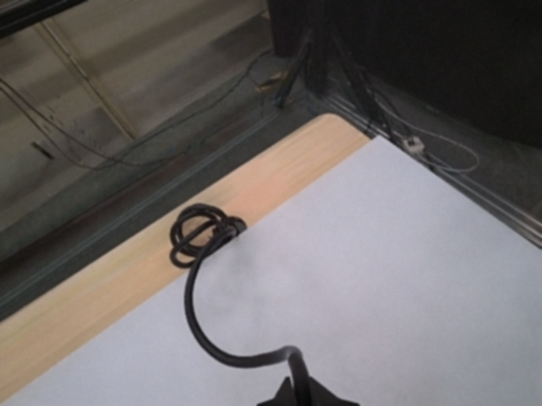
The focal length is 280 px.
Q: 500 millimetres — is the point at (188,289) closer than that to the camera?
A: Yes.
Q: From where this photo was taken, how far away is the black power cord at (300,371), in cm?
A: Roughly 11 centimetres.
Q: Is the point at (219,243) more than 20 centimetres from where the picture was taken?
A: Yes.
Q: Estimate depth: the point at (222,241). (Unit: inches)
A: Roughly 14 inches.
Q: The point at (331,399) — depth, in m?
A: Roughly 0.09 metres.
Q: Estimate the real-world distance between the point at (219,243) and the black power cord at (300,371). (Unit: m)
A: Roughly 0.24 metres.
